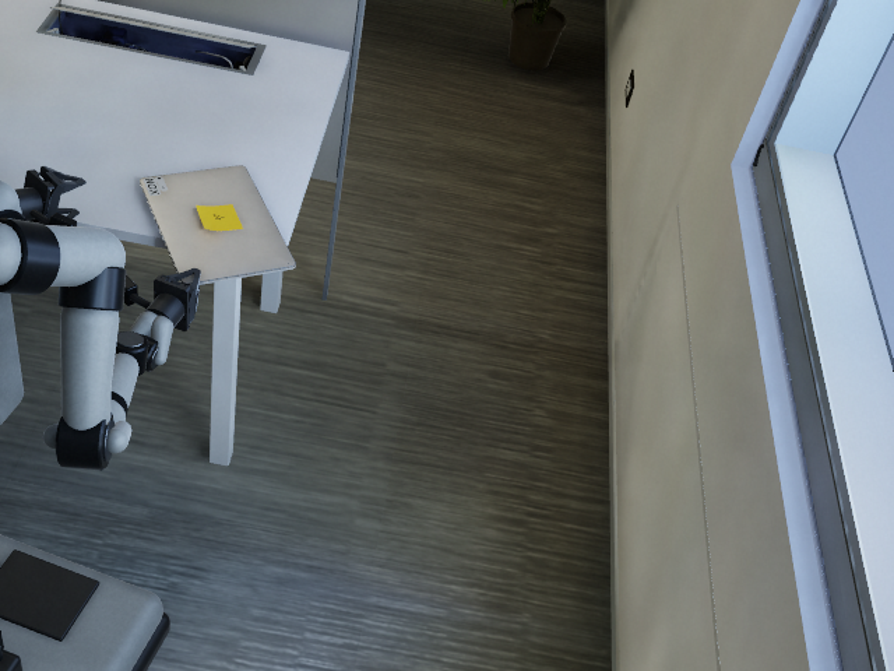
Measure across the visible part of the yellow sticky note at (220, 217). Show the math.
Real span: about 7.5 cm
Endpoints: (199, 218), (238, 217)
Span in the image = sqrt((238 - 199)^2 + (218 - 217)^2) = 39 px
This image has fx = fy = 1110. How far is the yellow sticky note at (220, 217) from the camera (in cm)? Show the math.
Depth = focal length * real span / span in the image = 1110 * 7.5 / 39 = 213.5 cm
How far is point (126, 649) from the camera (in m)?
2.231
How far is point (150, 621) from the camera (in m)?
2.294
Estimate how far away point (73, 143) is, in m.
2.276
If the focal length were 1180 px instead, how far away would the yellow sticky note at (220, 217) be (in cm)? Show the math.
Depth = focal length * real span / span in the image = 1180 * 7.5 / 39 = 226.9 cm
